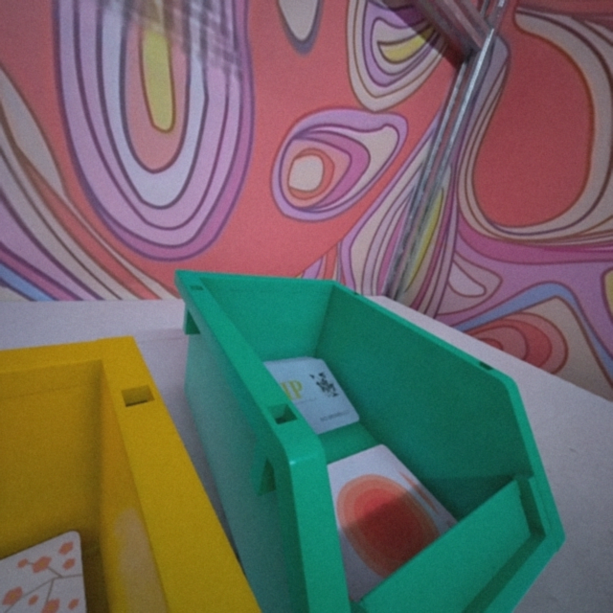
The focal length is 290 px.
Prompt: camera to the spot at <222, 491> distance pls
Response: 0.129 meters

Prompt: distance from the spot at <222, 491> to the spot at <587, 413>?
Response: 0.362 meters

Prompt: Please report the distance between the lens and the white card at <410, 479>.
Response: 0.157 meters

